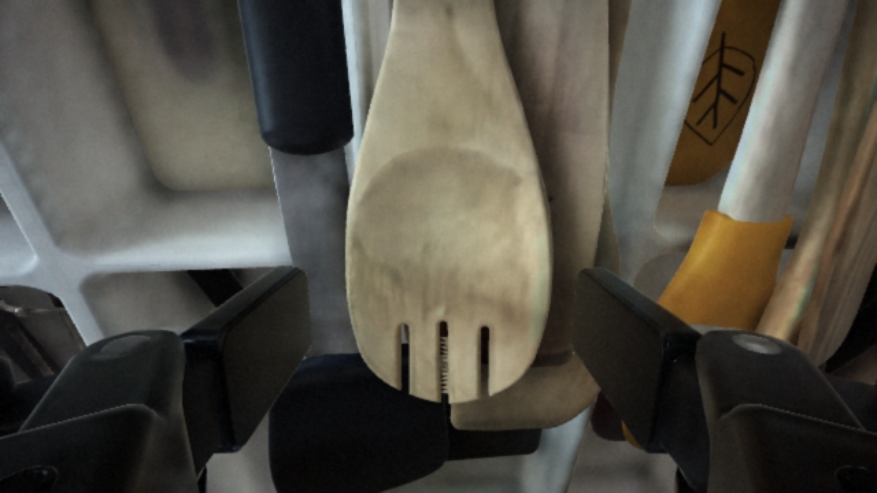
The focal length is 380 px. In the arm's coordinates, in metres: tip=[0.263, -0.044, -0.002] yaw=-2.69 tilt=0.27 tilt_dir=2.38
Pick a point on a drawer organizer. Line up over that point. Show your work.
Drawer organizer: at (11, 129)
Spot straight below the gripper: (436, 275)
Error right in the image ~ -0.108 m
Error up in the image ~ 0.041 m
Image right, in the arm's axes = (cos(yaw), sin(yaw)) = (cos(-2.69), sin(-2.69)) = (-0.900, -0.436)
Image up, in the arm's axes = (-sin(yaw), cos(yaw)) = (0.436, -0.900)
Move = error right * image right + error up * image up = -0.108 * (-0.900, -0.436) + 0.041 * (0.436, -0.900) = (0.115, 0.010) m
Target = tip + move = (0.263, -0.044) + (0.115, 0.010) = (0.378, -0.034) m
Distance to move = sqrt(0.115**2 + 0.010**2) = 0.115 m
Lined up before the move (within 0.02 m)? 0.115 >= 0.02, so no
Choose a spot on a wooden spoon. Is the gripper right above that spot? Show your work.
Wooden spoon: at (443, 221)
Spot straight below the gripper: (436, 275)
Error right in the image ~ 0.002 m
Error up in the image ~ 0.016 m
Image right, in the arm's axes = (cos(yaw), sin(yaw)) = (cos(-2.69), sin(-2.69)) = (-0.900, -0.436)
Image up, in the arm's axes = (-sin(yaw), cos(yaw)) = (0.436, -0.900)
Move = error right * image right + error up * image up = 0.002 * (-0.900, -0.436) + 0.016 * (0.436, -0.900) = (0.005, -0.015) m
Target = tip + move = (0.263, -0.044) + (0.005, -0.015) = (0.268, -0.059) m
Distance to move = sqrt(0.005**2 + (-0.015)**2) = 0.016 m
Lined up (within 0.02 m)? 0.016 < 0.02, so yes
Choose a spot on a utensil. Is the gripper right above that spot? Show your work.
Utensil: at (765, 174)
Spot straight below the gripper: (436, 275)
Error right in the image ~ 0.101 m
Error up in the image ~ 0.024 m
Image right, in the arm's axes = (cos(yaw), sin(yaw)) = (cos(-2.69), sin(-2.69)) = (-0.900, -0.436)
Image up, in the arm's axes = (-sin(yaw), cos(yaw)) = (0.436, -0.900)
Move = error right * image right + error up * image up = 0.101 * (-0.900, -0.436) + 0.024 * (0.436, -0.900) = (-0.080, -0.066) m
Target = tip + move = (0.263, -0.044) + (-0.080, -0.066) = (0.183, -0.110) m
Distance to move = sqrt((-0.080)**2 + (-0.066)**2) = 0.104 m
Lined up (within 0.02 m)? 0.104 >= 0.02, so no
